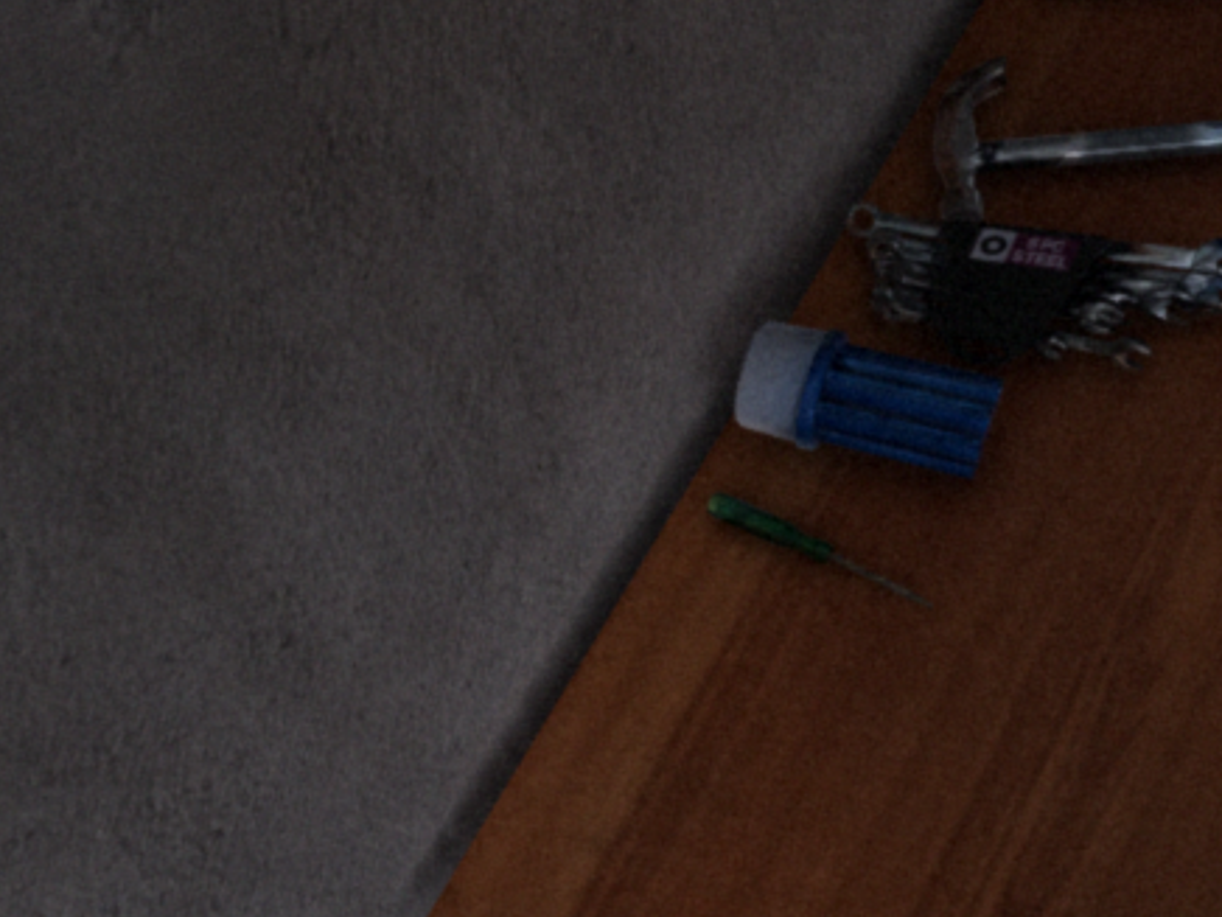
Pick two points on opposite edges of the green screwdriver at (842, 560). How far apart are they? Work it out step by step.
Physical span ~ 11.9 cm
Edges: (709, 499), (933, 603)
Span in the image = sqrt((933 - 709)**2 + (603 - 499)**2) = 247 px
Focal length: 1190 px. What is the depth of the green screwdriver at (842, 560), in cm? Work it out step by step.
Distance = focal length * physical span / span in the image = 1190 * 11.9 / 247 = 57.3 cm
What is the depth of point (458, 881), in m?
0.579
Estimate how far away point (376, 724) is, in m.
0.508
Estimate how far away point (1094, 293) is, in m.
0.587
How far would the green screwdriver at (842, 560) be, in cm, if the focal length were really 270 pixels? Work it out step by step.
Distance = focal length * physical span / span in the image = 270 * 11.9 / 247 = 13.0 cm
